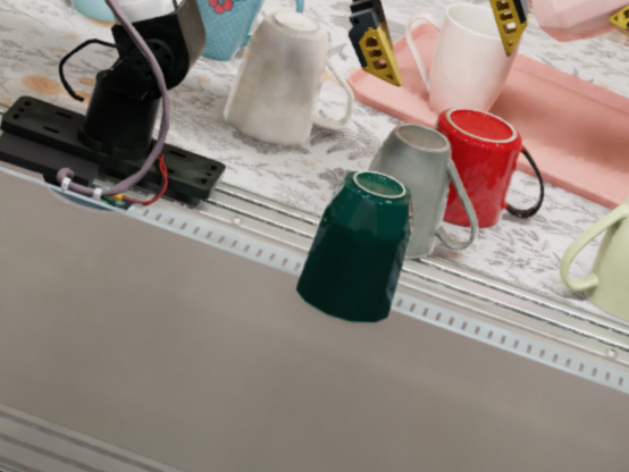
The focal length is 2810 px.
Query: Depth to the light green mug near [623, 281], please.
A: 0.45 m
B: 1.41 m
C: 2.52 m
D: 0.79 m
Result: C: 2.52 m
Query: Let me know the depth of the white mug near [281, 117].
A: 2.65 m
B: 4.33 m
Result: A: 2.65 m
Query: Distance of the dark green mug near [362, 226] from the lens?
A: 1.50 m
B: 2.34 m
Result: B: 2.34 m
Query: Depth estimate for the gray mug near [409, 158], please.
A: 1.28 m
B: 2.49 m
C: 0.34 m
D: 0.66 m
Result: B: 2.49 m
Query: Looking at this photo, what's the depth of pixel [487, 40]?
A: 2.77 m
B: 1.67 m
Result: A: 2.77 m
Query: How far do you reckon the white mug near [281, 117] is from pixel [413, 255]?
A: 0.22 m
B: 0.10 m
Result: A: 0.22 m
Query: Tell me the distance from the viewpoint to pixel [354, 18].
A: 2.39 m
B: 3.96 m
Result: A: 2.39 m
